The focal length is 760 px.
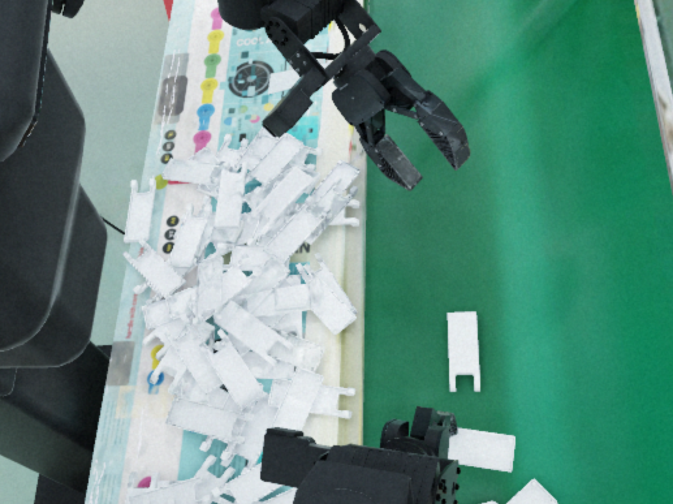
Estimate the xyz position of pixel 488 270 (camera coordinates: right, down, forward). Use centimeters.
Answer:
(20.7, 2.6, 104.3)

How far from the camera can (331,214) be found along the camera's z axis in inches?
42.52

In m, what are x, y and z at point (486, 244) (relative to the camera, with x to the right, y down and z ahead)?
(0.207, -0.010, 1.063)

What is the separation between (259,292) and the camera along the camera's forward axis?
3.361ft

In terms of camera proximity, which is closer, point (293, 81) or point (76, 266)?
point (76, 266)

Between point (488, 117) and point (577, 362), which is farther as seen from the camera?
point (488, 117)

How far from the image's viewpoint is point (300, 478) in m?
0.645

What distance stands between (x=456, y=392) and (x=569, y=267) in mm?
232

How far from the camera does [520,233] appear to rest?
1064 millimetres

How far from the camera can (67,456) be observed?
1071mm

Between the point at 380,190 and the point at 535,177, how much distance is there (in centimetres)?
22.1

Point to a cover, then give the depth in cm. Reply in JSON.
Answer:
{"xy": [477, 448], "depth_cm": 80.7}

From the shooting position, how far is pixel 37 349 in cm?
67.5

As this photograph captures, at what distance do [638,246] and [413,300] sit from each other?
30.5cm

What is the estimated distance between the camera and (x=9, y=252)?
53.0cm

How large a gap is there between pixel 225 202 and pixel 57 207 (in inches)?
19.15

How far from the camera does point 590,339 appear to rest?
0.975m

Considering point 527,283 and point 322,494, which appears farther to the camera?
point 527,283
